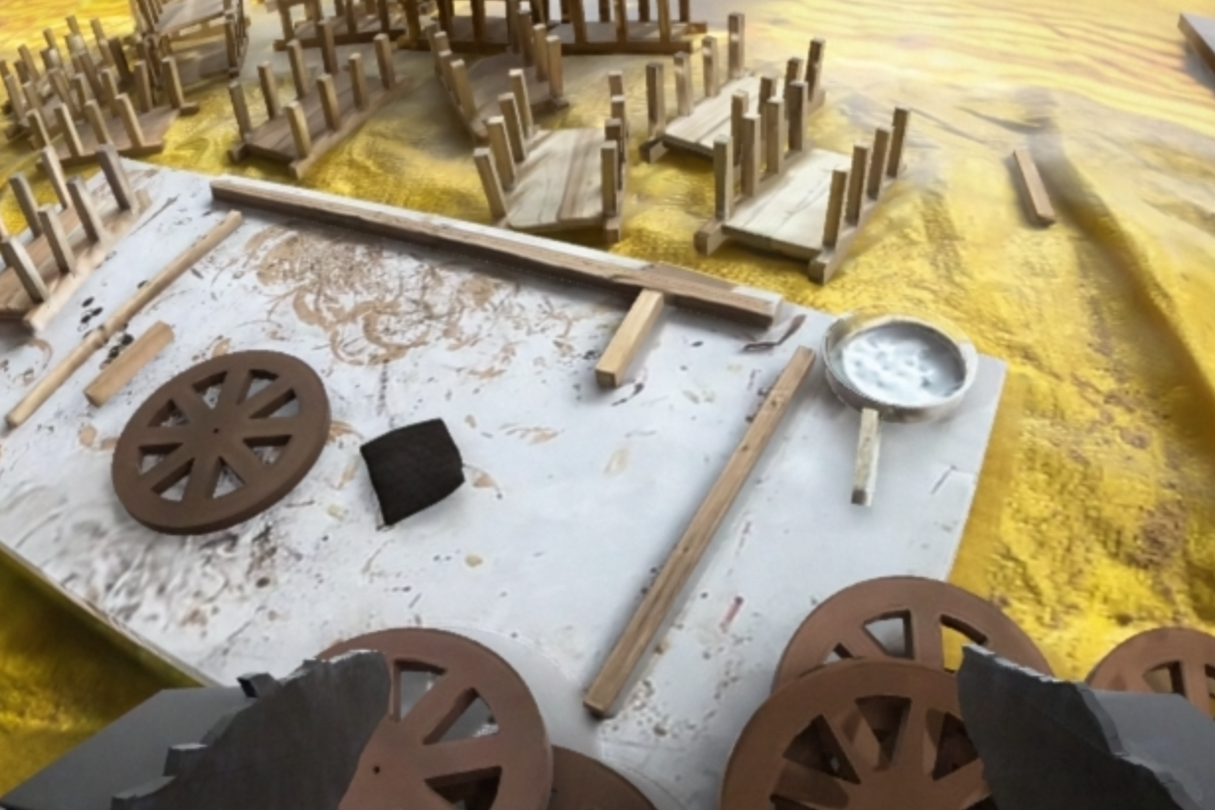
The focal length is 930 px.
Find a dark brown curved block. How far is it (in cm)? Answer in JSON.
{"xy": [398, 481], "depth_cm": 42.3}
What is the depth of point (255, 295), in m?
0.547
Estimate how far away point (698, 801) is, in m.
0.324
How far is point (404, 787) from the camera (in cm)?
30.8
